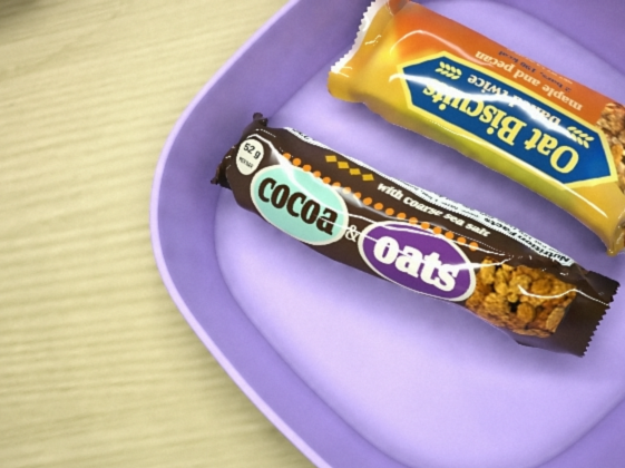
<question>What distance separates the snack bar at (309, 188) from the orange granola bar at (520, 136)? Tell me briefly.</question>
<answer>Around 69 mm.</answer>
<question>How long is the snack bar at (309, 188), measured along its longest visible side? Tell me briefly.</question>
<answer>About 127 mm.</answer>
<question>What depth does the camera see the snack bar at (309, 188) at? Tell me briefly.</question>
<answer>Roughly 202 mm from the viewpoint.</answer>
